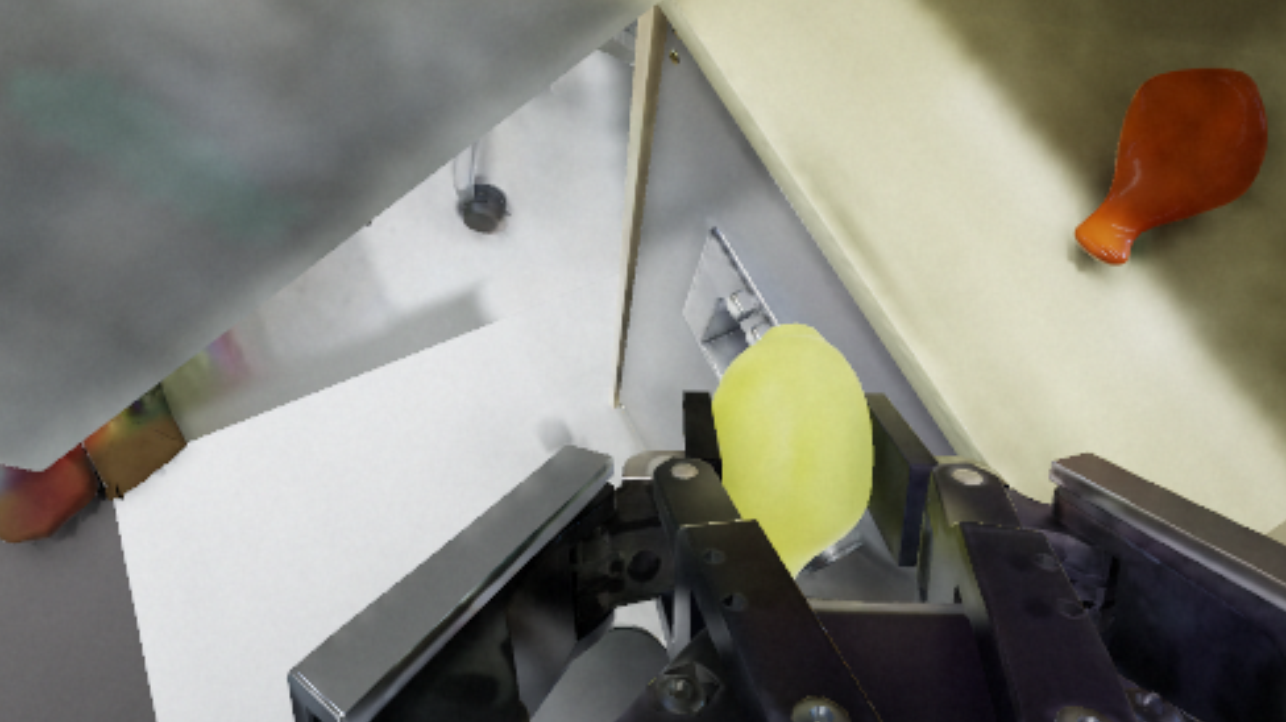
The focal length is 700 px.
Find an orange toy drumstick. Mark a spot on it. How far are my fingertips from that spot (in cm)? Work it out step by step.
Where the fingertips would meet: at (778, 422), depth ≈ 16.8 cm
Orange toy drumstick: at (1210, 146), depth ≈ 21.6 cm
Ahead = object depth - fingertip depth = 21.6 - 16.8 = 4.8 cm
Right of the fingertips ≈ 14.3 cm
Down from the fingertips ≈ -7.7 cm
Straight-line distance = √(ahead² + right² + down²) = √(4.8² + 14.3² + (-7.7)²) = 16.9 cm
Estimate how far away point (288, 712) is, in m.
0.811
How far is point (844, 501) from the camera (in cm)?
14.5
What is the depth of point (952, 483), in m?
0.118
